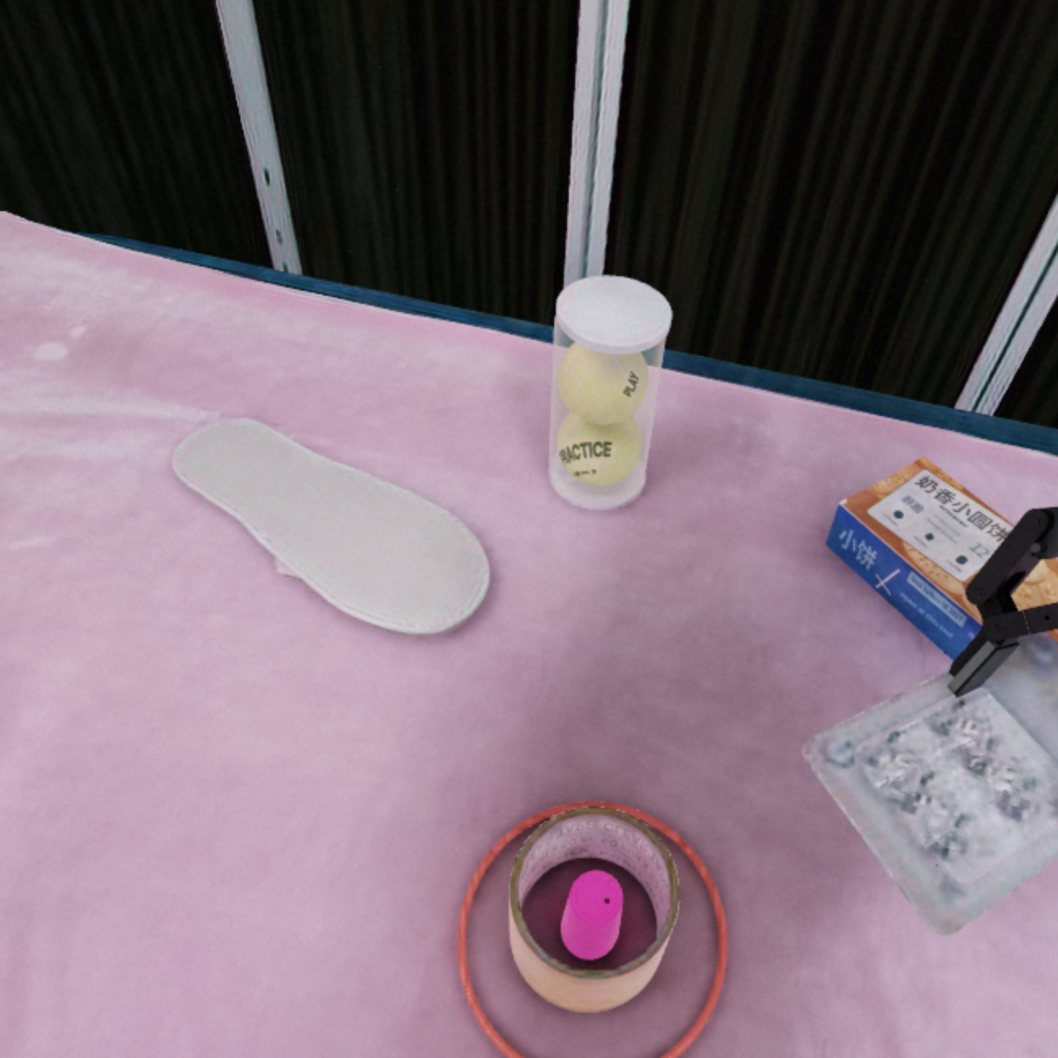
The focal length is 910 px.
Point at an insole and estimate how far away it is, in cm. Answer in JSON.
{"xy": [411, 556], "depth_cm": 64.1}
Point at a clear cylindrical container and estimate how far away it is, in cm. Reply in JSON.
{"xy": [603, 476], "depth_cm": 67.2}
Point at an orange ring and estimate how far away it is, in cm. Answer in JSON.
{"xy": [462, 935], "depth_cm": 48.3}
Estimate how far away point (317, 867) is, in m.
0.505
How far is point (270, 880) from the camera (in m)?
0.498
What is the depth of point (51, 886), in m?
0.486
